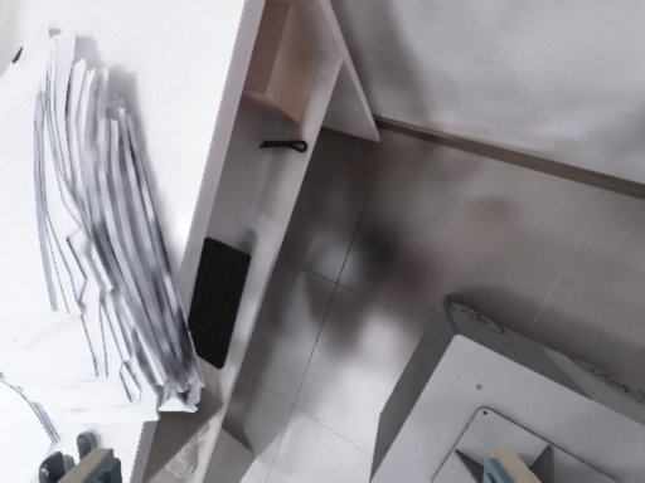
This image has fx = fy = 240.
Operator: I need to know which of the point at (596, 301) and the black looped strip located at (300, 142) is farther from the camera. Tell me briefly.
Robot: The point at (596, 301) is farther.
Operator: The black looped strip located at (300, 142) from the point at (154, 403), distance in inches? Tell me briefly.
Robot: Estimated: 15.4 inches.
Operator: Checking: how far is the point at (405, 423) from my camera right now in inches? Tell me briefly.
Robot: The point at (405, 423) sits about 22.9 inches away.
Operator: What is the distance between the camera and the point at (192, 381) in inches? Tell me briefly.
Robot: Roughly 9.4 inches.
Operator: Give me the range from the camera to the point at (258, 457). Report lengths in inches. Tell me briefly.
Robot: The point at (258, 457) sits about 44.9 inches away.
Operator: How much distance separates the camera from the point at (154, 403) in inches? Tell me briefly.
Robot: 8.1 inches from the camera.
